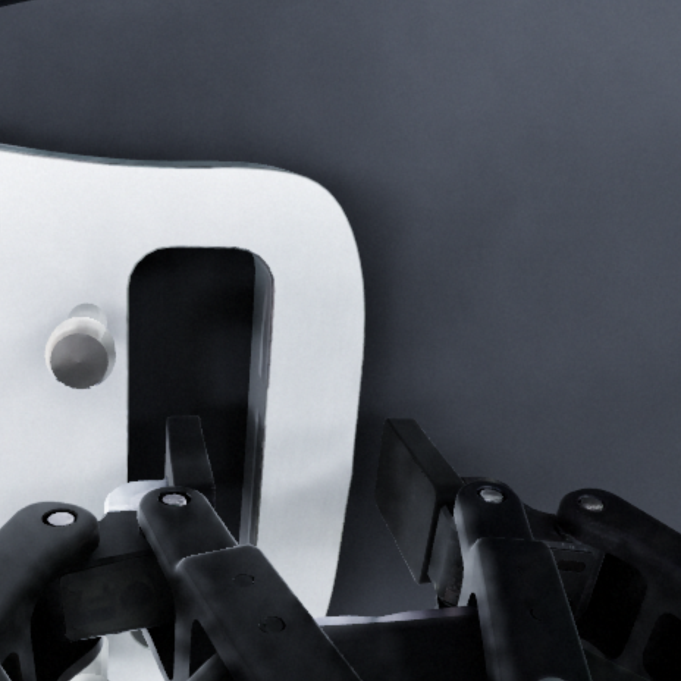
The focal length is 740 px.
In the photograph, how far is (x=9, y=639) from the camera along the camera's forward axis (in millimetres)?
83

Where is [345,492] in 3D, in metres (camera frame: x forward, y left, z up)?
(0.161, -0.002, -0.033)

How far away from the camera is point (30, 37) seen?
0.135 m

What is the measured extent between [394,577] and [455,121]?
4.76 inches

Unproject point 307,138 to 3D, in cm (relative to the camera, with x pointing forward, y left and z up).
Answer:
(15.8, 0.6, 4.4)

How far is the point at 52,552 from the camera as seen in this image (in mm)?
96

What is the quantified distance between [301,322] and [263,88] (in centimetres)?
5.1

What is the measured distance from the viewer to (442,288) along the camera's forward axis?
17.7cm

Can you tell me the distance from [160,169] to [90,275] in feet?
0.079

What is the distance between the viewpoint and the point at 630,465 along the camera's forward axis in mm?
211

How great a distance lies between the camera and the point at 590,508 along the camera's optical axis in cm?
12.7

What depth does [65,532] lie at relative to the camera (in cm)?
10.2

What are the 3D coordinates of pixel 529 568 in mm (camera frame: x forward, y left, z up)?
(99, -28, -32)

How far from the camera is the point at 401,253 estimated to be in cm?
17.2

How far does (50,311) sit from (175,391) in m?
0.042

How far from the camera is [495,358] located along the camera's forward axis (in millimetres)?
187
